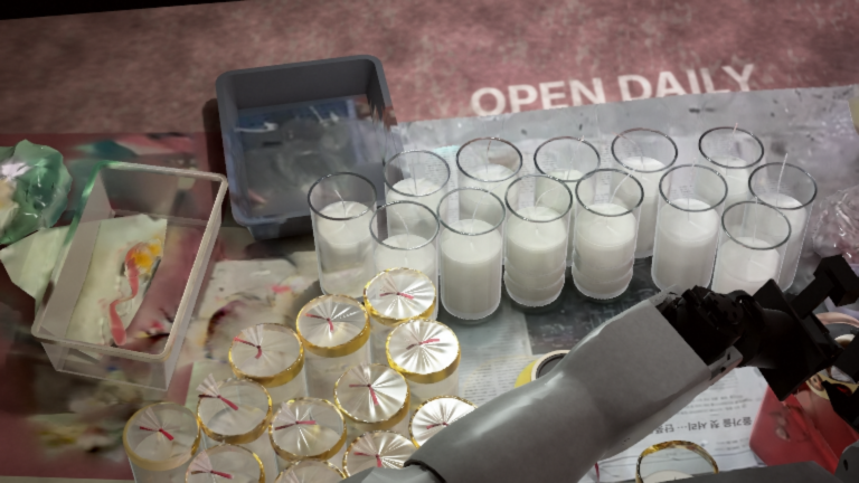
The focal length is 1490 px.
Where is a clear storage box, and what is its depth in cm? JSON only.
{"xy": [152, 193], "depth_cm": 194.1}
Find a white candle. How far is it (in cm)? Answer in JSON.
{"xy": [479, 243], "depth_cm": 172.9}
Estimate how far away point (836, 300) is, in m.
1.41
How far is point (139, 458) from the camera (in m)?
1.50
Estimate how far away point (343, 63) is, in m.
2.10
